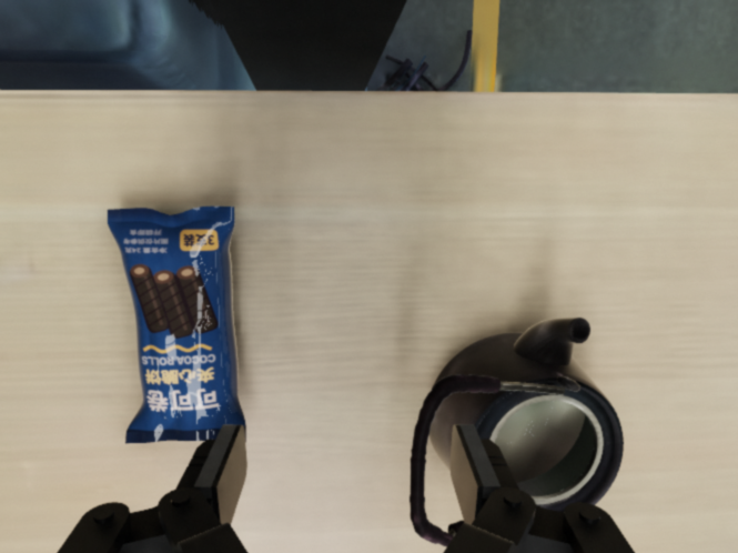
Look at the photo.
The gap from the gripper tips to point column 289, row 11 is around 34.8cm.
The blue snack packet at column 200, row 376 is positioned to the gripper's left.
Relative to the gripper, point column 210, row 150 is on the left.
